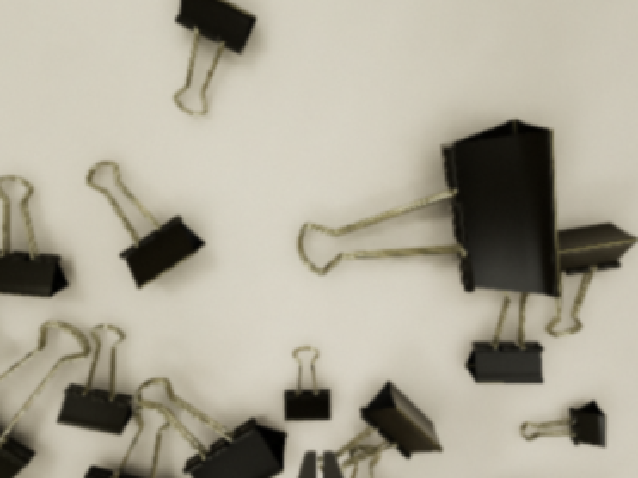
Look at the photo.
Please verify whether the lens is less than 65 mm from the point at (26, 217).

No.

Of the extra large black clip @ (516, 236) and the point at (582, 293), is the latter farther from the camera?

Yes.

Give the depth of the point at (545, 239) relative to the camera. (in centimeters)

Approximately 10.2 cm.

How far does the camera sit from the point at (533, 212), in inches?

Approximately 4.0 in.

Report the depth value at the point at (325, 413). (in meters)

Approximately 0.150 m.

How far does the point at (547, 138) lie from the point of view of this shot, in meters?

Approximately 0.090 m.

